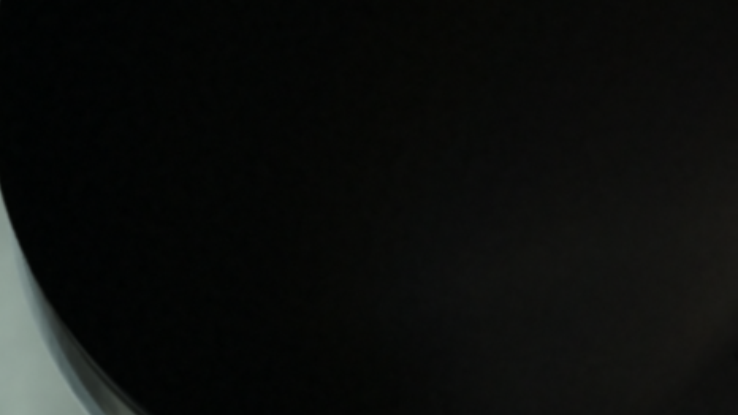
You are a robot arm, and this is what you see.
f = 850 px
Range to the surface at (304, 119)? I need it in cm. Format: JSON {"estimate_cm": 11.3}
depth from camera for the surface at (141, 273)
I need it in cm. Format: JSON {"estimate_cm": 11.0}
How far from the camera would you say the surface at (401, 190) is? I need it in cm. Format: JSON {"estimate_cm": 11.1}
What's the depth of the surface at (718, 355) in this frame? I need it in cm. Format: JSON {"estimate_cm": 10.6}
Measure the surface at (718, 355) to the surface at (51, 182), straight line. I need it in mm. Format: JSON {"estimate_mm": 89}
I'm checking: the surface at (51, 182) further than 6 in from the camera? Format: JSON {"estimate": false}
